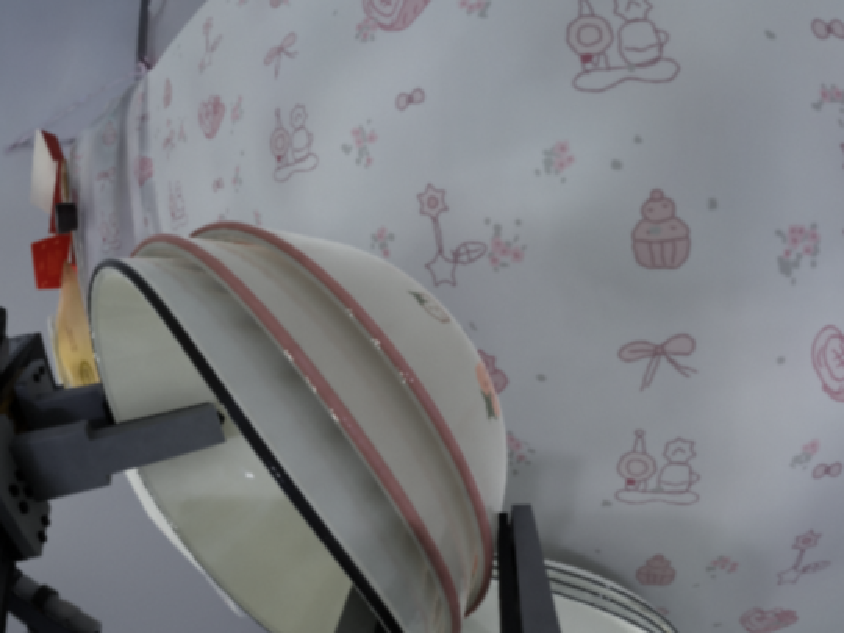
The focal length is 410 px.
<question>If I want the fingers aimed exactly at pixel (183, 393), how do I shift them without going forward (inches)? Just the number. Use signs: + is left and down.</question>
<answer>(+3.7, -0.3)</answer>
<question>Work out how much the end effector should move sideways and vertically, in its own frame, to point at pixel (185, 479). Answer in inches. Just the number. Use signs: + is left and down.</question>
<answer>(+3.9, +0.9)</answer>
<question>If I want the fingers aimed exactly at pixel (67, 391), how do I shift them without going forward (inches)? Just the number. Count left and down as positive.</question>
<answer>(+5.8, -0.3)</answer>
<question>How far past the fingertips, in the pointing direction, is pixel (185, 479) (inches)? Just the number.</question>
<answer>1.0</answer>
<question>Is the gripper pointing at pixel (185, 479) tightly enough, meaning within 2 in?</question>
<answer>no</answer>
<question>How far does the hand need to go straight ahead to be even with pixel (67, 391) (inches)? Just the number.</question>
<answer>0.7</answer>
